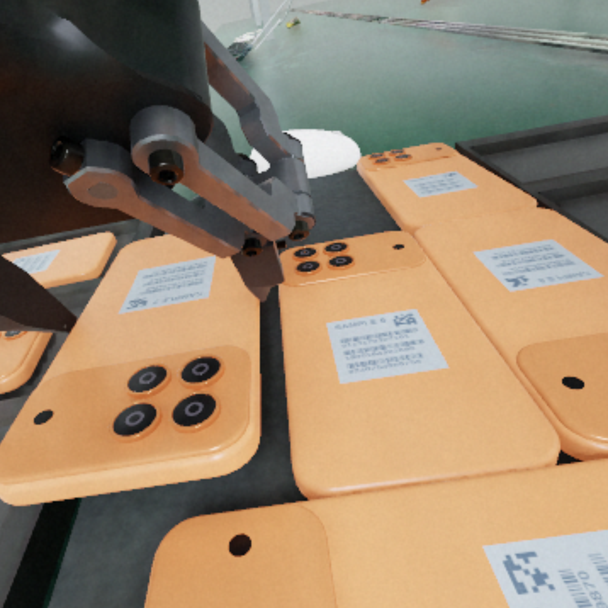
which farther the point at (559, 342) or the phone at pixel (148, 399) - the point at (559, 342)
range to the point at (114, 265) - 0.218 metres
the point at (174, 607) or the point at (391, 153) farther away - the point at (391, 153)
